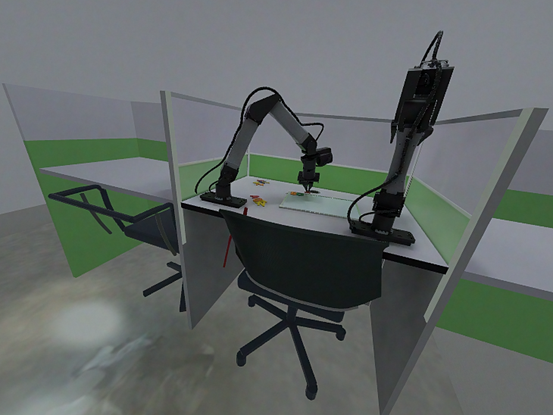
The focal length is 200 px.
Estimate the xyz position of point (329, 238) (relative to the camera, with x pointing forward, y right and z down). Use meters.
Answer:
(0.562, 0.145, 0.088)

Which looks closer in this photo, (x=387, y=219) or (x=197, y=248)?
(x=387, y=219)

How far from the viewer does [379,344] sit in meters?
1.014

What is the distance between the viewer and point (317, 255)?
23.77 inches

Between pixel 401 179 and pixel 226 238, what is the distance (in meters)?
0.993

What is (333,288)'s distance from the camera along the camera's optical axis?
672 millimetres

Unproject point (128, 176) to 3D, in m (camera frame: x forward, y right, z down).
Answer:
(1.103, -0.807, -0.166)

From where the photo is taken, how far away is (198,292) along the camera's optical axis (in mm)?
1086

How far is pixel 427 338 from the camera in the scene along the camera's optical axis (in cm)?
63.9

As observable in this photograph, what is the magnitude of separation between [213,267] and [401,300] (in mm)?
956

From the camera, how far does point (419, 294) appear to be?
709 mm

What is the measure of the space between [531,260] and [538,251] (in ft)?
0.371

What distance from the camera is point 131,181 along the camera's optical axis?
1.035 m

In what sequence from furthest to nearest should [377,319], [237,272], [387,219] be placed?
[237,272] → [377,319] → [387,219]

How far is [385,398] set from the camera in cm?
80.5

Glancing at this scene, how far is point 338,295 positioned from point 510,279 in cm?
45.3

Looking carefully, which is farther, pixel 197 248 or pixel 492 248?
pixel 197 248
